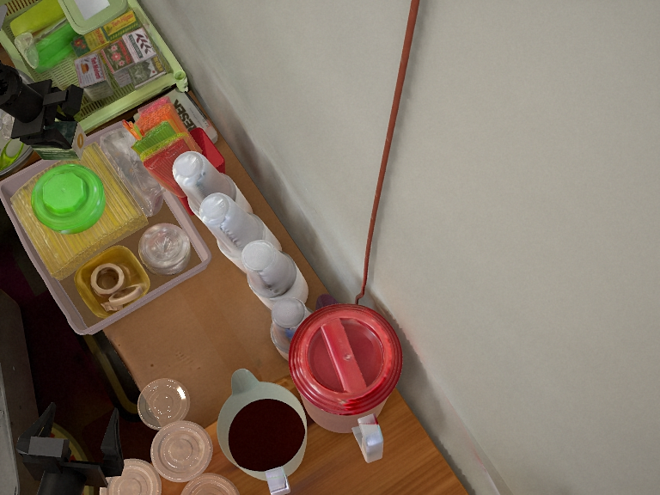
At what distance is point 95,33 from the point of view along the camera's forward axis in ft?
5.628

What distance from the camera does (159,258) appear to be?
62.64 inches

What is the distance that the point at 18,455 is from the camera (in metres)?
1.543

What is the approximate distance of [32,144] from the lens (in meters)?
1.444

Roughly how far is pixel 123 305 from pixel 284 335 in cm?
35.0

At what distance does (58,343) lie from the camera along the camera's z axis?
1862mm

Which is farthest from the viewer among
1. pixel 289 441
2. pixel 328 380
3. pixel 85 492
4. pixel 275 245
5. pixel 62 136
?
pixel 85 492

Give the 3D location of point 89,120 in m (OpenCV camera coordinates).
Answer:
(-0.476, -0.251, 1.654)

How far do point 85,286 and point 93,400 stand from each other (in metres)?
0.347

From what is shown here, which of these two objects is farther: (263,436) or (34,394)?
(34,394)

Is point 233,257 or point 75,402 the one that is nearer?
point 233,257

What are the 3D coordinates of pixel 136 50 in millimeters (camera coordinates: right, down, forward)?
(-393, -400, 1694)

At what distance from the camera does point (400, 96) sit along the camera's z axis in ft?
2.413

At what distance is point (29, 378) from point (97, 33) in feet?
2.394

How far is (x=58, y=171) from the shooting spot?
1.585 metres

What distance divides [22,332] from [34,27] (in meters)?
0.645

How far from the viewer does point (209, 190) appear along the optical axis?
142.8cm
